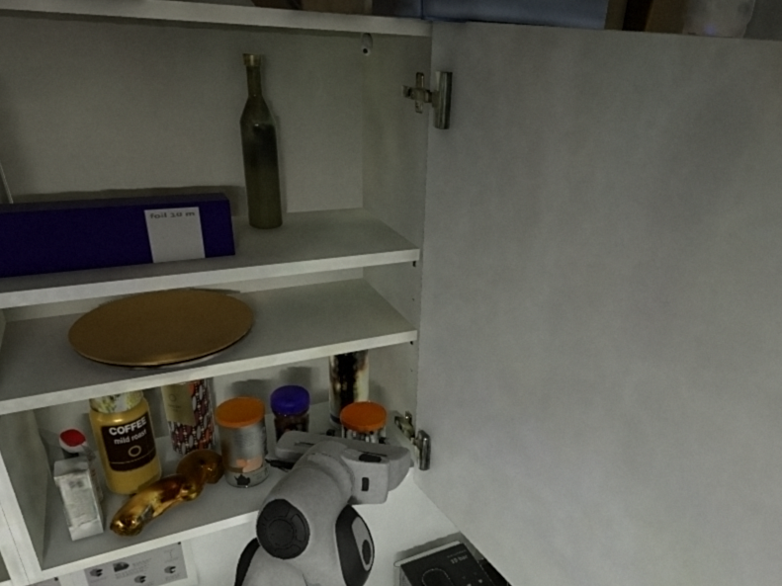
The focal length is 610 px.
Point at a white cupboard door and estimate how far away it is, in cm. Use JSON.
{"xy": [679, 246], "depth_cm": 54.6}
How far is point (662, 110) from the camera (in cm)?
52.9
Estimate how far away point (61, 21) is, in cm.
79.8
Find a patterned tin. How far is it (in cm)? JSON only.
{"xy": [183, 420], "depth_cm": 104.0}
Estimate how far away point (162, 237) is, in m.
0.791
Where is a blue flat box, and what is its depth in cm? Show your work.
Position in the image: (174, 221)
Opposite edges: (90, 199), (94, 268)
Size in the image = sqrt((94 - 90)^2 + (268 - 199)^2) = 69 px
Real size: about 8.5 cm
Distance from the camera = focal length * real size / size in the image = 610 * 8.5 / 69 = 75.1 cm
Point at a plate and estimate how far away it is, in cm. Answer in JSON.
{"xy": [190, 327], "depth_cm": 91.7}
